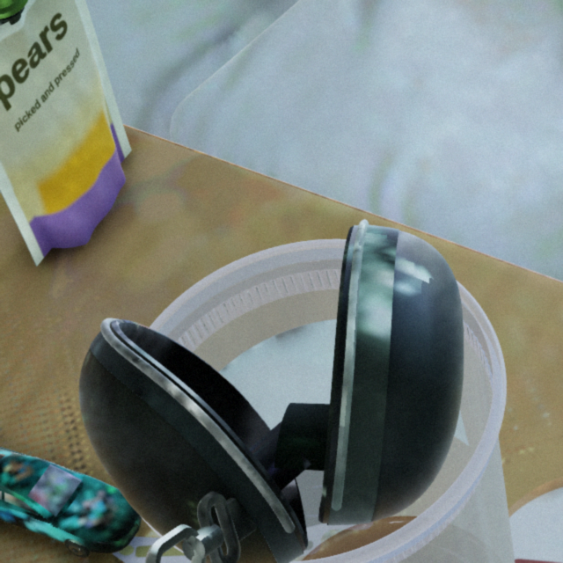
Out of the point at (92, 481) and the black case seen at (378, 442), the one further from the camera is the point at (92, 481).
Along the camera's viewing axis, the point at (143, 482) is 20.7 inches out.
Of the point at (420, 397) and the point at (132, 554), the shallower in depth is the point at (420, 397).
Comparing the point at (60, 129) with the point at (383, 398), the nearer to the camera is the point at (383, 398).
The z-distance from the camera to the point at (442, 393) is 20.3 inches.
